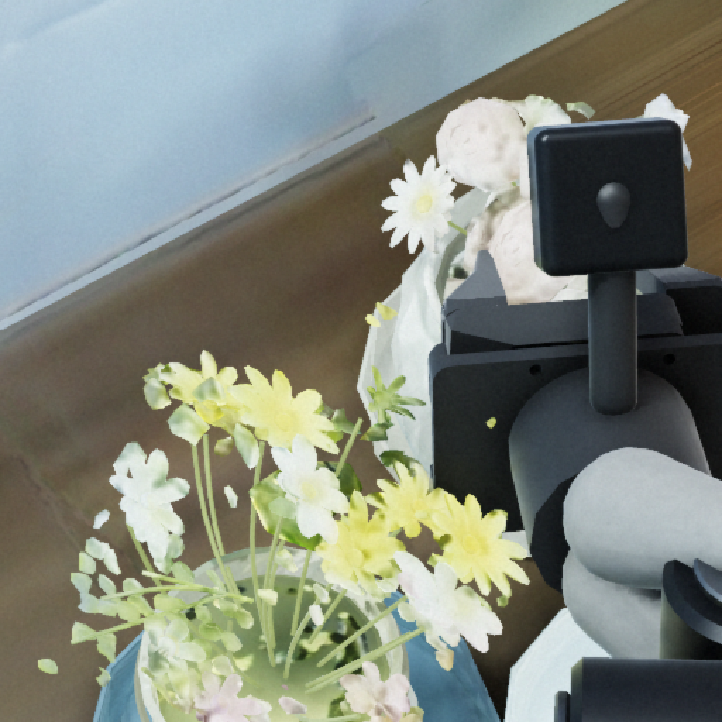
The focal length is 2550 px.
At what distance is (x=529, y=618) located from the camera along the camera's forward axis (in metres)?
0.89

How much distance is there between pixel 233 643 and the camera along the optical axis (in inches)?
28.20

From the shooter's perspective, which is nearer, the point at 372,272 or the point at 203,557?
the point at 203,557

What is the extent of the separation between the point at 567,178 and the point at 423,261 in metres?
0.16

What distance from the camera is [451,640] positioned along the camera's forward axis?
725mm

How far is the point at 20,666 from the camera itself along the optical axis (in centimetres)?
88.3

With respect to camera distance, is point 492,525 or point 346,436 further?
point 346,436

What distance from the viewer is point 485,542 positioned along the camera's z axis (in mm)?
751

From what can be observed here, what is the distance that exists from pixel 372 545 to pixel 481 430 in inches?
2.39

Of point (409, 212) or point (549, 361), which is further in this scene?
point (409, 212)

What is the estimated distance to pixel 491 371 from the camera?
75.6cm

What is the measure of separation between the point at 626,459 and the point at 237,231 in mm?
309

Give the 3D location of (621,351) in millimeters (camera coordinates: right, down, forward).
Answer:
(75, -3, 729)

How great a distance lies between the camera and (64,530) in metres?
0.91

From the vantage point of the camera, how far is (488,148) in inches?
33.76

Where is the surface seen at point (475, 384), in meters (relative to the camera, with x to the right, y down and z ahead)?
(0.034, 0.007, 0.758)

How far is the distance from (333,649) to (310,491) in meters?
0.10

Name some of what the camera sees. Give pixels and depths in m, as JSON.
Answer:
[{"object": "white pot", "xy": [258, 660], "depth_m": 0.799}]
